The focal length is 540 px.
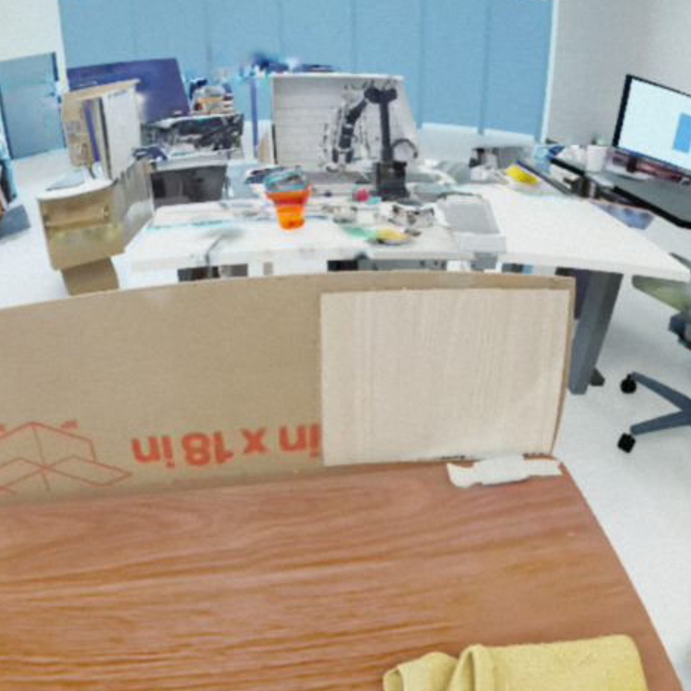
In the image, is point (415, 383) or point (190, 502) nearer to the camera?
point (190, 502)

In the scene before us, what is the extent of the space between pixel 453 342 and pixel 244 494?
20.8 centimetres

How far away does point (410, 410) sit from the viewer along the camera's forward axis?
445 millimetres

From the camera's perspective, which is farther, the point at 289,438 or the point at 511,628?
the point at 289,438

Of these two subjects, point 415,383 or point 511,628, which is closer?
point 511,628

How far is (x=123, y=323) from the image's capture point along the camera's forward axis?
378 millimetres

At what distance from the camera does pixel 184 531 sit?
0.373 metres

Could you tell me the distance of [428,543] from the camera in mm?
377

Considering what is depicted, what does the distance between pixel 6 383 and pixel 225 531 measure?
0.707 feet

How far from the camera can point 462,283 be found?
1.385 feet

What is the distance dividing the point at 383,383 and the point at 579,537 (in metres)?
0.203

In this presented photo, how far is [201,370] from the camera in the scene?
40.3 cm

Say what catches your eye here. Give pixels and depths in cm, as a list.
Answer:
- light wood grain board (426, 398): 44.3 cm

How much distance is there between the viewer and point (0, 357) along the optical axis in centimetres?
36.3

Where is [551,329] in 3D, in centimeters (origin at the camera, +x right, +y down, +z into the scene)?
(17.6, -2.0, 44.4)

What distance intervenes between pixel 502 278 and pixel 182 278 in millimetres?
1201

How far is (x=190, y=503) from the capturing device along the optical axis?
397 millimetres

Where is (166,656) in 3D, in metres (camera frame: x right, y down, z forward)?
(-0.111, 0.193, 0.283)
